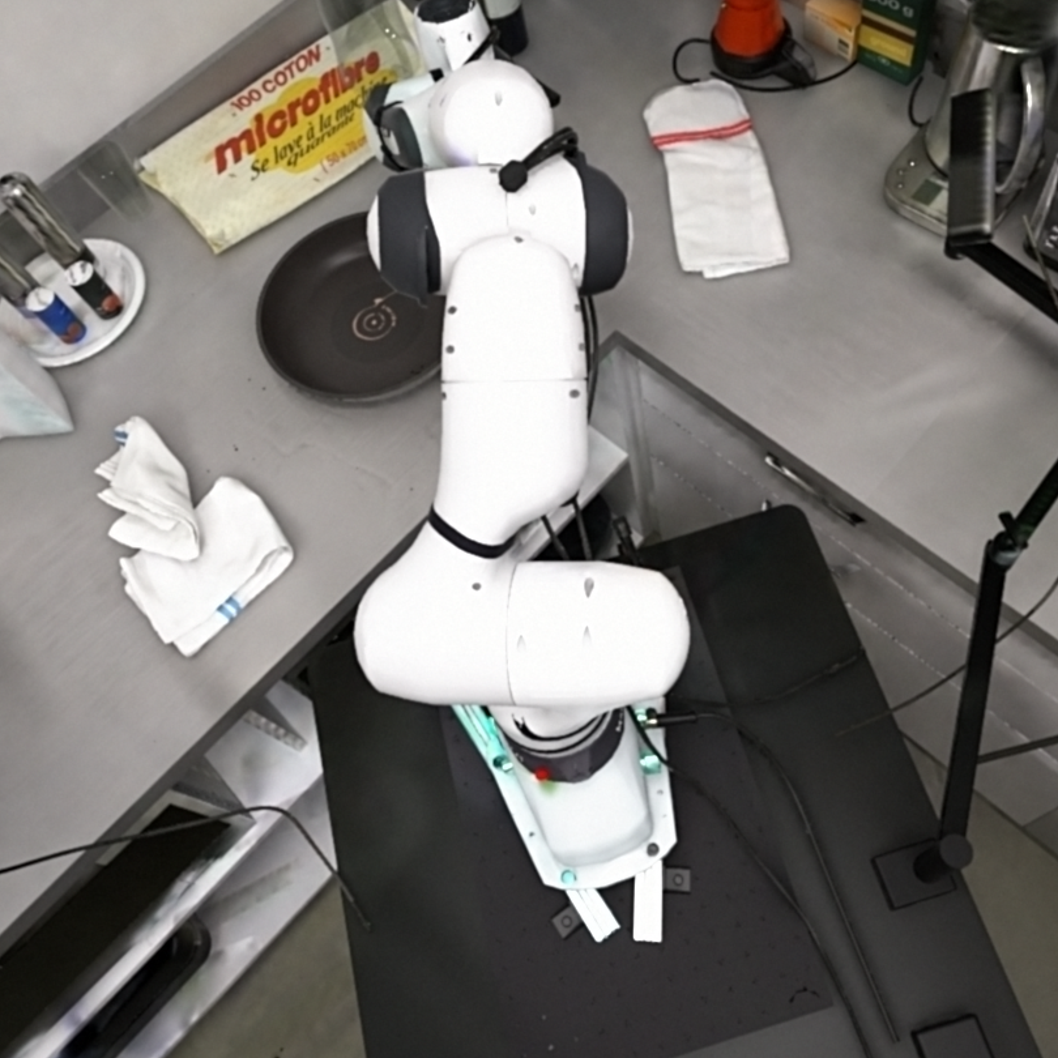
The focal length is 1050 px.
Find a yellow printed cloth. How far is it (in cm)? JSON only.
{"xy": [229, 200], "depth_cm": 162.3}
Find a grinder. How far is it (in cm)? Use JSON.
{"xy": [55, 239], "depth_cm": 148.0}
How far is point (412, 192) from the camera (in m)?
0.823
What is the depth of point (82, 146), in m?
1.586
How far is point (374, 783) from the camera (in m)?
1.138
